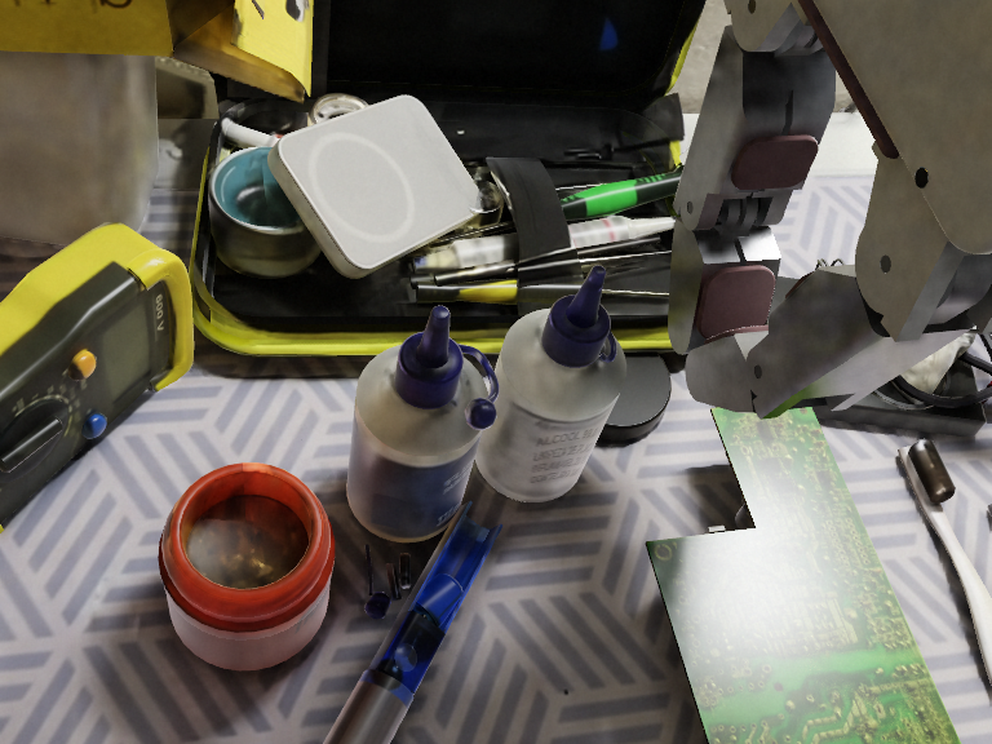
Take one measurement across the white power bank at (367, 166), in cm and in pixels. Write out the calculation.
Physical size ≈ 7.5 cm
Opposite edges: (340, 116), (413, 251)
Size in the image = √((413 - 340)² + (251 - 116)²) = 153 px
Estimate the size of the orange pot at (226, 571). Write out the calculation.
Physical size ≈ 8.3 cm
Opposite edges: (246, 462), (246, 670)
Size in the image = 670 - 462 = 208 px
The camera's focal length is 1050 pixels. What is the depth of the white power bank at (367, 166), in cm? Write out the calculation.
Distance = focal length · physical size / size in the image = 1050 · 7.5 / 153 = 51.5 cm
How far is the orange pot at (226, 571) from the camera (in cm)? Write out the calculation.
Distance = focal length · physical size / size in the image = 1050 · 8.3 / 208 = 41.9 cm
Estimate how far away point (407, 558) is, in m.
0.446
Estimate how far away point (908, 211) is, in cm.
27.7
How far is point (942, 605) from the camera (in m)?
0.482
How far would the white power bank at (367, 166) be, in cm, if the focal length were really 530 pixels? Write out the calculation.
Distance = focal length · physical size / size in the image = 530 · 7.5 / 153 = 26.0 cm
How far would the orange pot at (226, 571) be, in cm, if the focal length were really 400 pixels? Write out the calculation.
Distance = focal length · physical size / size in the image = 400 · 8.3 / 208 = 16.0 cm
